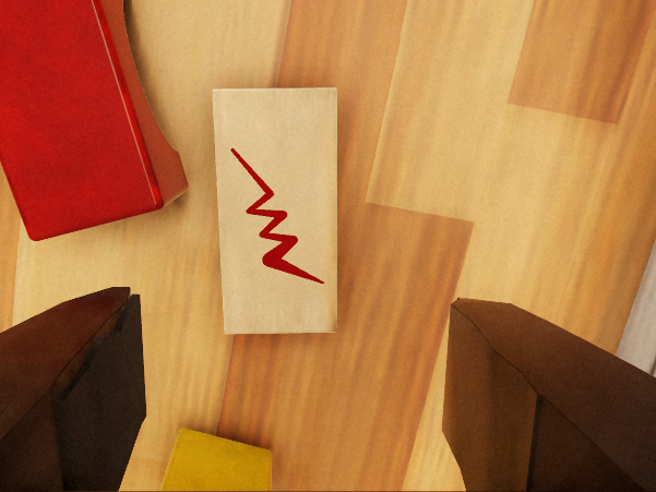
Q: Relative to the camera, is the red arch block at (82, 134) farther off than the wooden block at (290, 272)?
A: no
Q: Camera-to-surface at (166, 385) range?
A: 15.0 cm
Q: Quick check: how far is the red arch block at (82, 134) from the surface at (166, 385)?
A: 7.9 cm
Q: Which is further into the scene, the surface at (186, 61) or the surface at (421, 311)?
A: the surface at (421, 311)
